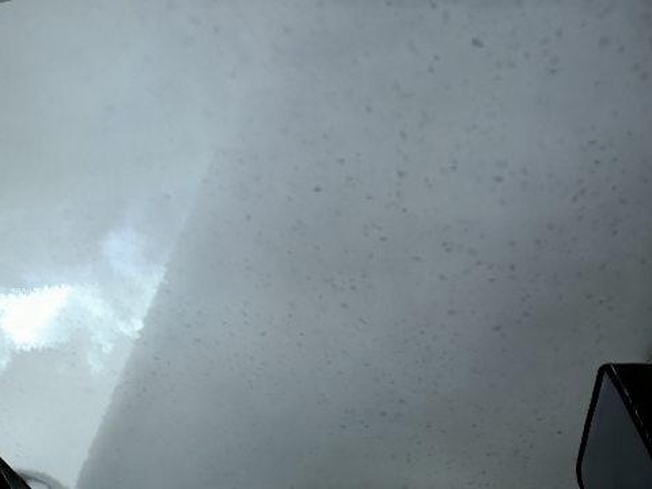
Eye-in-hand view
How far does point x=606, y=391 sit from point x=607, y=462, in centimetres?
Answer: approximately 0.9 cm
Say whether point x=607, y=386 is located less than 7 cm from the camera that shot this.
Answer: no
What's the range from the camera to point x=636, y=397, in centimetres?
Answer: approximately 8.4 cm
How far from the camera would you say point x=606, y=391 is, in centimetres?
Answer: approximately 9.1 cm
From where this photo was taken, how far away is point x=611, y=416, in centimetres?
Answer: approximately 8.9 cm
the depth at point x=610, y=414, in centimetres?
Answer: approximately 9.0 cm
